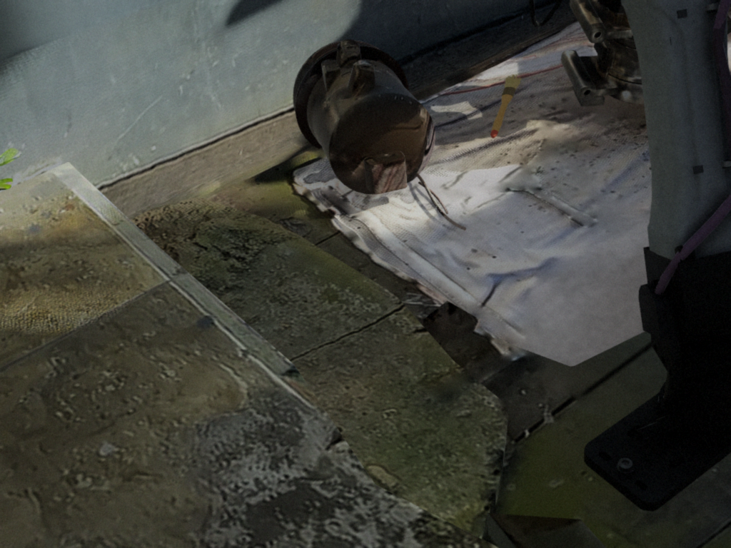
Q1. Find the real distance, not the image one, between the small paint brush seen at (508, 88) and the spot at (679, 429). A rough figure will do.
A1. It comes to 0.53 m.

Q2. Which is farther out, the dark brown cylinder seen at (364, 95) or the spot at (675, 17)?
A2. The dark brown cylinder seen at (364, 95) is further.

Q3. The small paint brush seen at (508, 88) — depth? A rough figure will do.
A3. 1.18 m from the camera.

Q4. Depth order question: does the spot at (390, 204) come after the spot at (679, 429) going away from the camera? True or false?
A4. True

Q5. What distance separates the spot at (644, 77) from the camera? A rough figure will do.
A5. Roughly 0.71 m.

